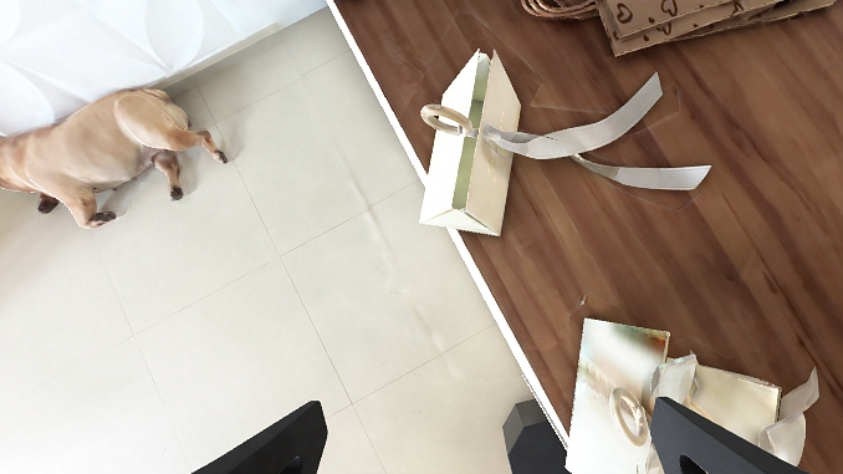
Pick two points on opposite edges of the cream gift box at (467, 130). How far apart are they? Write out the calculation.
Physical span ≈ 14.0 cm
Edge pixels: (452, 228), (480, 52)
Span in pixels = sqrt((480 - 452)^2 + (228 - 52)^2) = 178 px
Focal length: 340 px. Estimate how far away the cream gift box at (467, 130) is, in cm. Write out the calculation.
Distance from the camera = focal length * physical span / span in pixels = 340 * 14.0 / 178 = 26.7 cm
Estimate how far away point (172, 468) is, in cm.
116.5
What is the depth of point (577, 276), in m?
0.306
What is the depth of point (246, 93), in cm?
129.9
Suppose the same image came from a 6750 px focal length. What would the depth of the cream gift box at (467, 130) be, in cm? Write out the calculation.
Distance from the camera = focal length * physical span / span in pixels = 6750 * 14.0 / 178 = 530.9 cm
